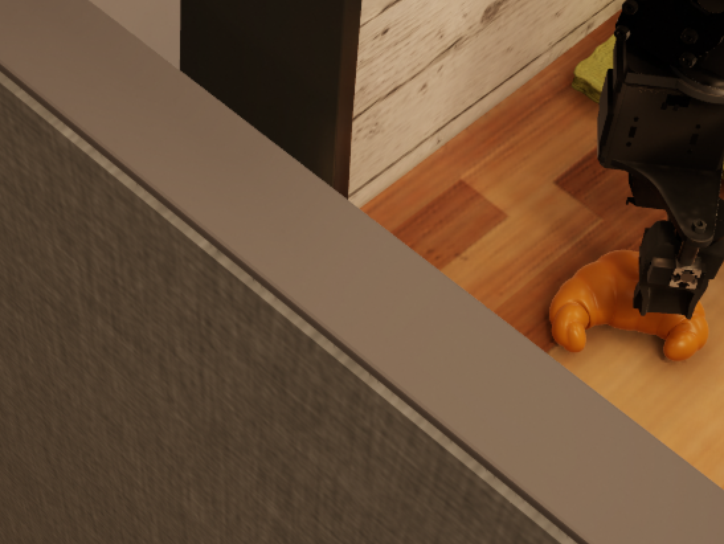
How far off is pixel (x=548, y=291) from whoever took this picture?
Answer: 68.1 centimeters
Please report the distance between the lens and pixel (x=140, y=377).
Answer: 45.7 centimeters
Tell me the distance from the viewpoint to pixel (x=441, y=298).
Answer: 36.2 centimeters
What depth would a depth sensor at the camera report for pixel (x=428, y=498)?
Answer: 36.7 centimeters
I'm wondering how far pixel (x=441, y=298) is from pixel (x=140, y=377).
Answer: 12.8 centimeters
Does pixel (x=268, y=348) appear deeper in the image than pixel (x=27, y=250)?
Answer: no
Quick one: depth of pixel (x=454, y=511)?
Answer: 36.1 centimeters
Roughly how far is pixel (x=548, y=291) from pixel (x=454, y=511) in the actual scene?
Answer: 32.9 centimeters
